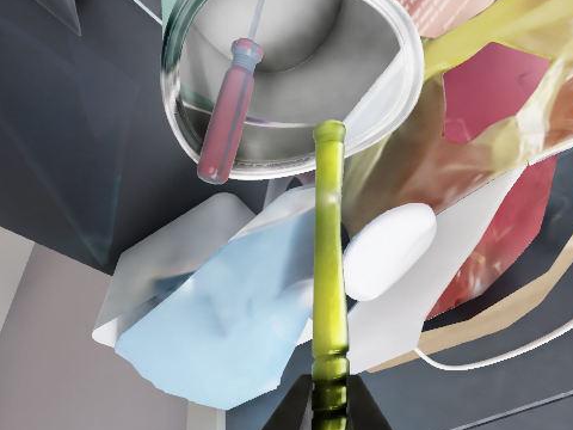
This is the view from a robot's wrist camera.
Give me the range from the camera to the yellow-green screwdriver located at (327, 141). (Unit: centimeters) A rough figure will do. Somewhere near 13 centimeters.
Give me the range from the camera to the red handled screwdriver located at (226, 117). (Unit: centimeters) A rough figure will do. Somewhere near 17 centimeters.
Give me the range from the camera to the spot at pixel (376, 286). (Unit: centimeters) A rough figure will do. Somewhere near 22 centimeters.
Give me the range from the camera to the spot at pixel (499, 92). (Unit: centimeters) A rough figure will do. Somewhere near 27 centimeters.
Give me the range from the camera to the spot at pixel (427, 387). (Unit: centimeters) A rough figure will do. Somewhere near 38 centimeters.
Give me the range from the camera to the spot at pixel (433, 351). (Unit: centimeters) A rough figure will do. Somewhere near 39 centimeters.
